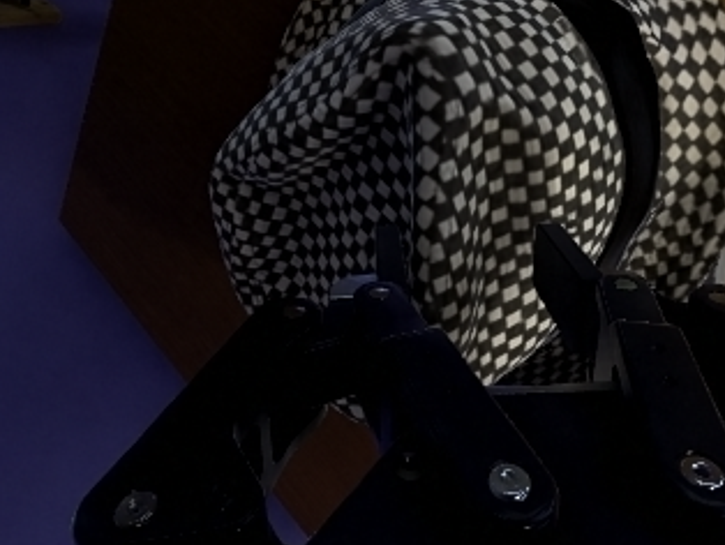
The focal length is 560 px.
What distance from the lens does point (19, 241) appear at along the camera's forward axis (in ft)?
1.826

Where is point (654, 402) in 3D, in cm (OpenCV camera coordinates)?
(4.5, 1.9, 8.6)

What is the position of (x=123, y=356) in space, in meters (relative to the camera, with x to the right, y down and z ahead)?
(-0.211, 0.068, 0.538)

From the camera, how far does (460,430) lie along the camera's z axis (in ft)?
0.272

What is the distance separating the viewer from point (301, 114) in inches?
7.14

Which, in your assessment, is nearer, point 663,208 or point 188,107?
point 663,208

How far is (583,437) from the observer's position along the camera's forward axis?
9.0 centimetres

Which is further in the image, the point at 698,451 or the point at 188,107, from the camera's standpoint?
the point at 188,107

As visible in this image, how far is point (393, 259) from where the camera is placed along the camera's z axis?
145 millimetres

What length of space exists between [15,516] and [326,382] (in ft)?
1.359

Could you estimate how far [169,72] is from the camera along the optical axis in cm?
38.3

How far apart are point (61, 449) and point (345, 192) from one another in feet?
1.253

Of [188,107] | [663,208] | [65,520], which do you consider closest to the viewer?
[663,208]

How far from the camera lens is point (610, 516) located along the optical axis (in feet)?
0.256

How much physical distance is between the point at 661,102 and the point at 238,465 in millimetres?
197

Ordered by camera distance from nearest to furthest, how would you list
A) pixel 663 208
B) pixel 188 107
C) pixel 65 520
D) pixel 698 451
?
pixel 698 451
pixel 663 208
pixel 188 107
pixel 65 520

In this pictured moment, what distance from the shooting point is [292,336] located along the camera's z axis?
0.371 ft

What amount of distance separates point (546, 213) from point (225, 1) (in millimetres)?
254

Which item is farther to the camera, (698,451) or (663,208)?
(663,208)

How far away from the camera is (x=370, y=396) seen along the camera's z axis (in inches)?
5.16

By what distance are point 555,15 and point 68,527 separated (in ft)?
1.537

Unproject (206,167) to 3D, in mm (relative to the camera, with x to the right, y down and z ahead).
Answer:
(-109, -79, 398)

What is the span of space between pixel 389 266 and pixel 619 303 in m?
0.054
